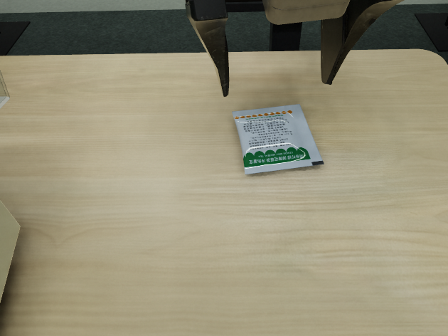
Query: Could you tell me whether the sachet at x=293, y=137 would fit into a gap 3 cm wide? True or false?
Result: false
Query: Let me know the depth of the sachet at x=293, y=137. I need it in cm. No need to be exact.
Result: Maybe 35 cm.
